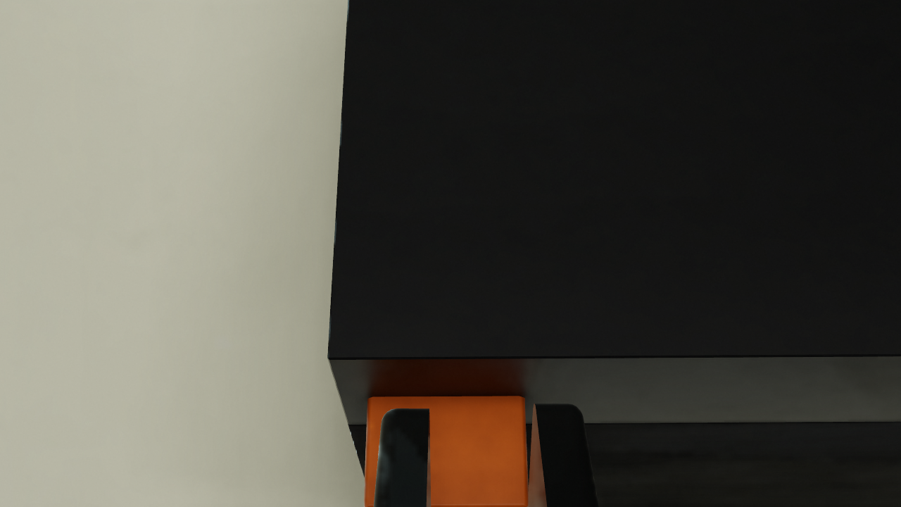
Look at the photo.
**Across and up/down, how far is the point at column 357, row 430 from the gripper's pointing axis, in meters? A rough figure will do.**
0.02 meters to the left, 0.03 meters down

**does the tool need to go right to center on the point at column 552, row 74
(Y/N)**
Y

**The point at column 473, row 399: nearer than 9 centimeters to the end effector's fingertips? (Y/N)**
Y

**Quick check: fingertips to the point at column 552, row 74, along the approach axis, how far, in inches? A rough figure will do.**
3 inches

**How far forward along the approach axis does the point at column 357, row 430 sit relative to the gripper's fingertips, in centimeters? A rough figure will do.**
4 centimeters

